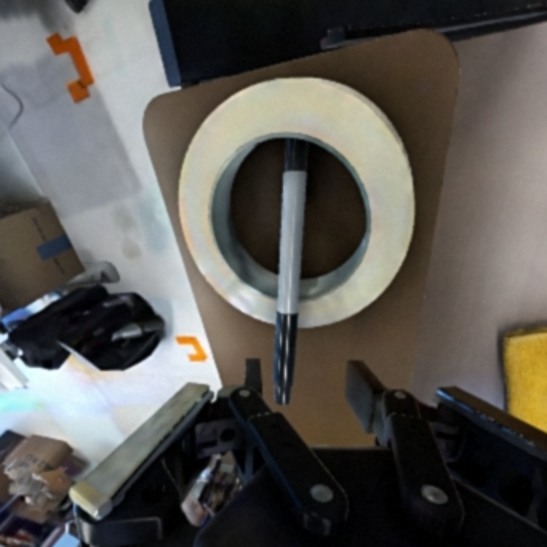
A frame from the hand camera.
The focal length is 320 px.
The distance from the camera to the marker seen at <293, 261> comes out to 0.162 meters.
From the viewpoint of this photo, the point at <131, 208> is 1.216 meters away.
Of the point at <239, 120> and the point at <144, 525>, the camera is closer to the point at <144, 525>.
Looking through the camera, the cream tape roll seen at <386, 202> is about 0.143 meters away.
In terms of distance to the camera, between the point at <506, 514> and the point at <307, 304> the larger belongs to the point at <307, 304>.
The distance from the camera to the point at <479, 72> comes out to 0.249 meters.
